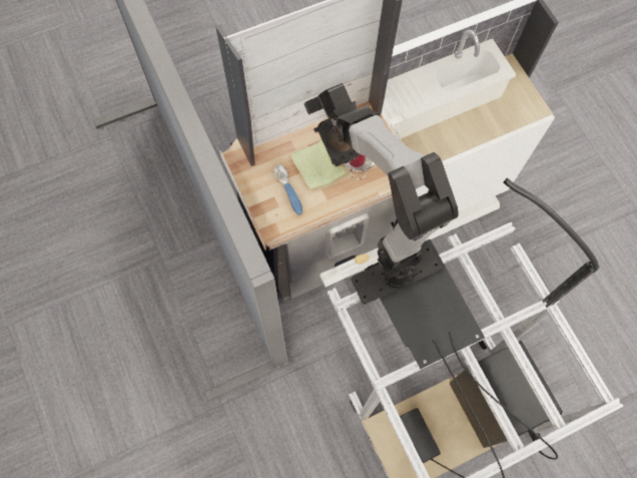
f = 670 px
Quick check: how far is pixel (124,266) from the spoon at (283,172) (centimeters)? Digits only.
80
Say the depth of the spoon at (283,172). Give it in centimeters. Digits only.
161
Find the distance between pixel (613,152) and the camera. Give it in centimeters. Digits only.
232
